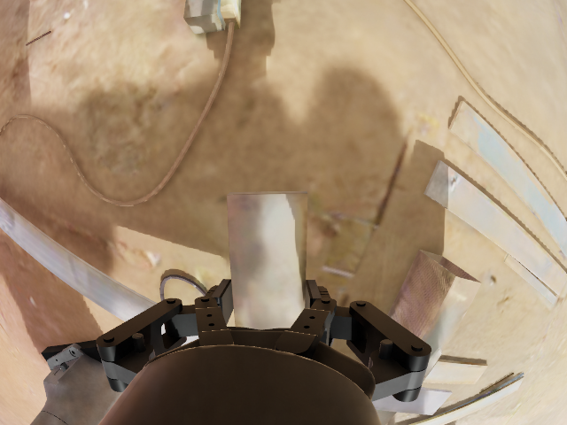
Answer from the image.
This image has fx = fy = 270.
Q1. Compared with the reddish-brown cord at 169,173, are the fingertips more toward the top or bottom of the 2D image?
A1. bottom

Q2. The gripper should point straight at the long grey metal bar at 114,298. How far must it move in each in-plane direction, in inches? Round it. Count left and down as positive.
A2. (7, 2)

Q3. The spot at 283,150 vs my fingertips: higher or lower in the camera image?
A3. higher

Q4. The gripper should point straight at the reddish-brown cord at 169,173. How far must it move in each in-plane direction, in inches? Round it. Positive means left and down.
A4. (5, -4)

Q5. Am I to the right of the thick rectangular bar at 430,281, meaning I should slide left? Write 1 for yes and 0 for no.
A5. 0

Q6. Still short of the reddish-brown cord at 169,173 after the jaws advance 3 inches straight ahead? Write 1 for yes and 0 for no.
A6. 1

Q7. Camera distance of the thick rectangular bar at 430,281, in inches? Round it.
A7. 11

